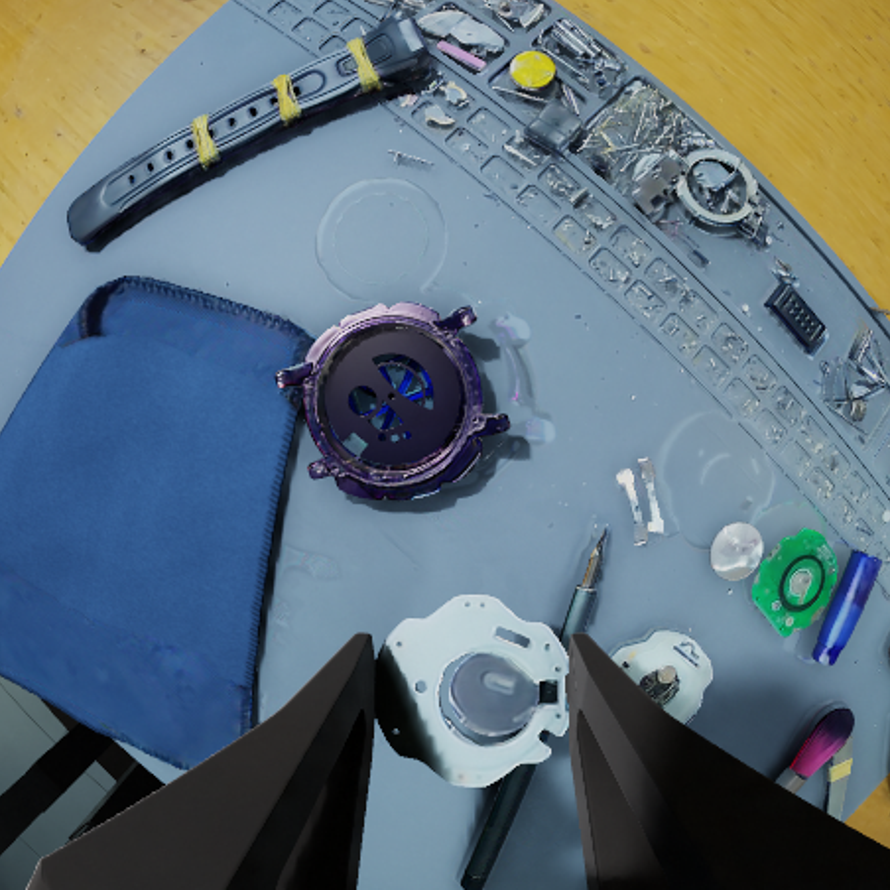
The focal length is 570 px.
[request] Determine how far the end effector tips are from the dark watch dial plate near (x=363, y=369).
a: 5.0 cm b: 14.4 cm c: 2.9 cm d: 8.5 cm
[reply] d: 8.5 cm
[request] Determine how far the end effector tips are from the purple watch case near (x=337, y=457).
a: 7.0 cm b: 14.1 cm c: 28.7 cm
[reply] a: 7.0 cm
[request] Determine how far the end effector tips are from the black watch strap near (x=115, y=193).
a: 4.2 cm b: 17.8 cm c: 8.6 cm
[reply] b: 17.8 cm
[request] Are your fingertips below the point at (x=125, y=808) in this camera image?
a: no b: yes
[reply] a: no
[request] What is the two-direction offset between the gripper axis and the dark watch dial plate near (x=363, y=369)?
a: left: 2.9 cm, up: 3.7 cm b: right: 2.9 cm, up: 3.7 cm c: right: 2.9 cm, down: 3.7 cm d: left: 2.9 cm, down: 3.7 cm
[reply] a: left: 2.9 cm, up: 3.7 cm
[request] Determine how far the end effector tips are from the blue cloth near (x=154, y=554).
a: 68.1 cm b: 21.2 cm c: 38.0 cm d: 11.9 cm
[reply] d: 11.9 cm
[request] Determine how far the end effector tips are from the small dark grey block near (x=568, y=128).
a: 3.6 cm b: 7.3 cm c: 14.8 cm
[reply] c: 14.8 cm
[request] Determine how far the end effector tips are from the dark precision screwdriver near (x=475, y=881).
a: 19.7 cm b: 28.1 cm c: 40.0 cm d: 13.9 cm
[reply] d: 13.9 cm
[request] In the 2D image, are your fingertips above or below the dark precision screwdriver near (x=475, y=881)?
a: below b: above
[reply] b: above
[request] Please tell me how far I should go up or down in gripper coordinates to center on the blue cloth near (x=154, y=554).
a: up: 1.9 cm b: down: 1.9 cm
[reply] b: down: 1.9 cm
